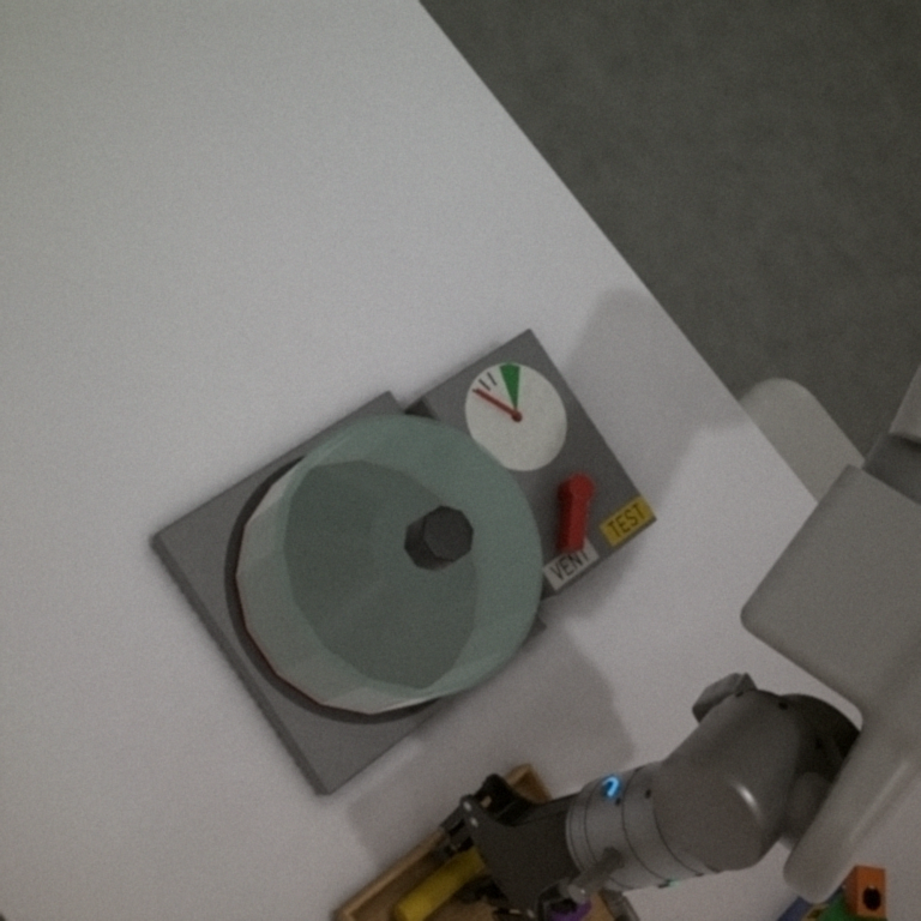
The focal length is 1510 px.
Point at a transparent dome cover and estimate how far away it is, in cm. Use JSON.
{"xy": [422, 509], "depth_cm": 83.1}
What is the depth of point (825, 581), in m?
0.661
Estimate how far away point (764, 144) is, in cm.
218.0
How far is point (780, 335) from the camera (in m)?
2.095
